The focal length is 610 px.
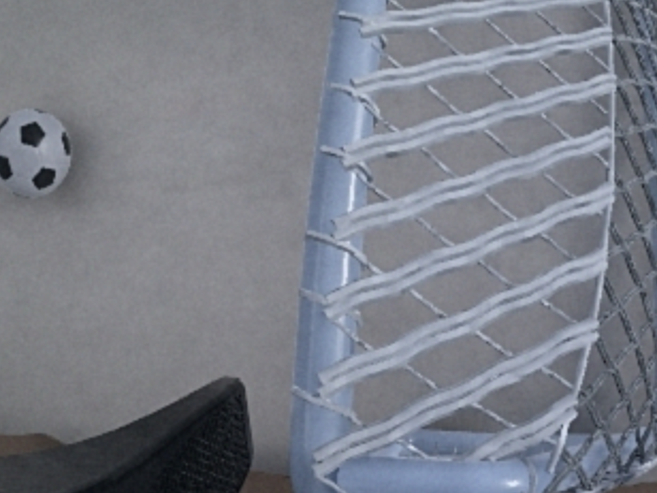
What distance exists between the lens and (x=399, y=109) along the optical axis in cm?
21.7

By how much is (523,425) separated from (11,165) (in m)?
0.206

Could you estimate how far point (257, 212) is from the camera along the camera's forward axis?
8.73 inches

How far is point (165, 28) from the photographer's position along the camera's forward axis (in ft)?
0.807

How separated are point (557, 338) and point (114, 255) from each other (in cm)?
19.0

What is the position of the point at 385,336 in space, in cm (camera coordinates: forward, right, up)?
(20.4, 1.8, -3.0)

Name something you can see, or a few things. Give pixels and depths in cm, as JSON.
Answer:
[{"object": "goal", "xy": [342, 479], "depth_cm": 7.4}]

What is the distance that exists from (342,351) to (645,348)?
0.150m

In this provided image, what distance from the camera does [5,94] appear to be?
26.0cm

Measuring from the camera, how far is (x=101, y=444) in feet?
0.292

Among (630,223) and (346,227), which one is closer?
(346,227)

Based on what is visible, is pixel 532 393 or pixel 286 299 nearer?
pixel 532 393

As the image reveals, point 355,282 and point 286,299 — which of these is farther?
point 286,299

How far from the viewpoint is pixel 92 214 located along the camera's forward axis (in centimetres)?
23.6

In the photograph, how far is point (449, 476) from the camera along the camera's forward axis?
0.072m

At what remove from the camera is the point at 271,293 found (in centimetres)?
21.5

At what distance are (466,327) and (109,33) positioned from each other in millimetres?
233

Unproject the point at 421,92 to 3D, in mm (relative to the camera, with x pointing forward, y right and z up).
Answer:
(217, 33, 56)
